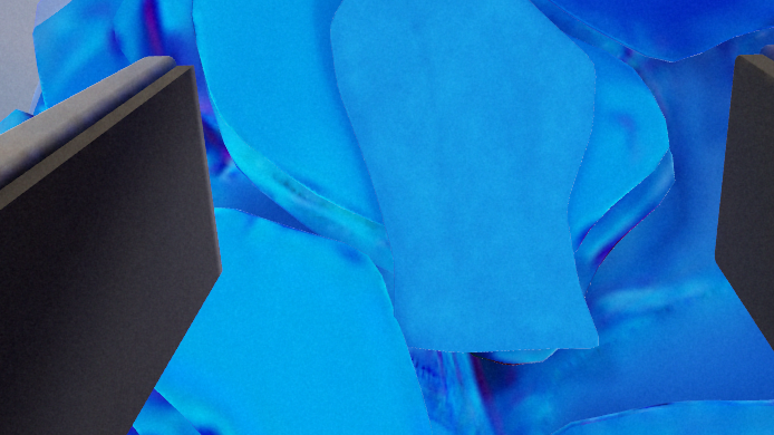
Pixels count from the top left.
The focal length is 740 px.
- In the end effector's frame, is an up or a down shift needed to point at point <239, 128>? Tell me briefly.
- Move the gripper down.
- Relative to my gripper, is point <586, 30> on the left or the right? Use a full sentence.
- To line up with point <586, 30>, the gripper must shift right.
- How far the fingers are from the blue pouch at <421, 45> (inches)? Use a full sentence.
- The blue pouch at <421, 45> is located 3.1 in from the end effector's fingertips.
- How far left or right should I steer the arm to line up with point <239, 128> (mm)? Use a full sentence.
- Centering the tool tip on point <239, 128> calls for a sideways translation of 55 mm to the left.
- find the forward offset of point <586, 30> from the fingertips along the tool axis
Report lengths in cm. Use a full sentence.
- In the gripper's forward direction, the gap from the tips to point <586, 30> measures 10.1 cm.
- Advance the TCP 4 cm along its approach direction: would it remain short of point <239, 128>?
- Yes.
